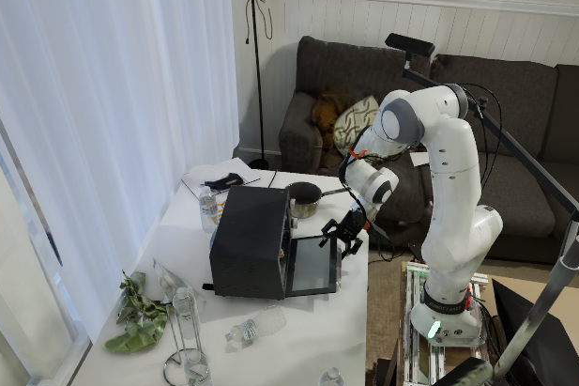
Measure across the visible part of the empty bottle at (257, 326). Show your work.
Actual size ~ 18.7 cm
Opposite edges: (227, 342), (283, 313)
Size in the image = sqrt((283 - 227)**2 + (342 - 313)**2) = 63 px
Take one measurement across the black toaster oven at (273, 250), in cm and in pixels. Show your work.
Actual size ~ 39.3 cm
Opposite edges: (270, 299), (278, 187)
Size in the image = sqrt((278 - 270)**2 + (299 - 187)**2) = 112 px
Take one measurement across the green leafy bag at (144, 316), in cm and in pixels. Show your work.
Actual size ~ 15.6 cm
Opposite edges: (117, 309), (165, 322)
Size in the image = sqrt((165 - 117)**2 + (322 - 309)**2) = 50 px
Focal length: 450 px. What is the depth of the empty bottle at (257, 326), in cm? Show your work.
Distance = focal length * actual size / size in the image = 450 * 18.7 / 63 = 133.6 cm
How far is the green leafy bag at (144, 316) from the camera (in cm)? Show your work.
Distance = focal length * actual size / size in the image = 450 * 15.6 / 50 = 140.4 cm
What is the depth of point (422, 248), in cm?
110.9
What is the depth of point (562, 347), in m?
1.215
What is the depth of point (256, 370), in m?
1.287
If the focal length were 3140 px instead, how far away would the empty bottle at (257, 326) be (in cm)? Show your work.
Distance = focal length * actual size / size in the image = 3140 * 18.7 / 63 = 932.0 cm
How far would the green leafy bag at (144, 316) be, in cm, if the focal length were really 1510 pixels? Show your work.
Distance = focal length * actual size / size in the image = 1510 * 15.6 / 50 = 471.1 cm
